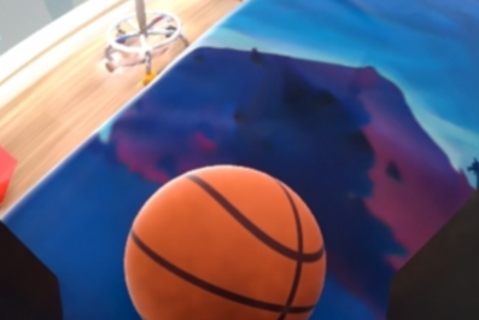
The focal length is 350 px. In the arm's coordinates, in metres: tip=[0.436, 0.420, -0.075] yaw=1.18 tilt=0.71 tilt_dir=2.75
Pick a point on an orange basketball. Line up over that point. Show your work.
Orange basketball: at (205, 250)
Going straight down, the gripper lands at: (224, 316)
Gap right in the image: about -0.004 m
Gap up in the image: about 0.015 m
Image right, in the arm's axes = (cos(yaw), sin(yaw)) = (cos(1.18), sin(1.18)) = (0.381, 0.925)
Image up, in the arm's axes = (-sin(yaw), cos(yaw)) = (-0.925, 0.381)
Move = gap right * image right + gap up * image up = -0.004 * (0.381, 0.925) + 0.015 * (-0.925, 0.381) = (-0.015, 0.002) m
Target = tip + move = (0.436, 0.420) + (-0.015, 0.002) = (0.421, 0.422) m
Length of the move = sqrt((-0.015)^2 + 0.002^2) = 0.015 m
Lined up before the move (within 0.02 m)? 0.015 < 0.02, so yes
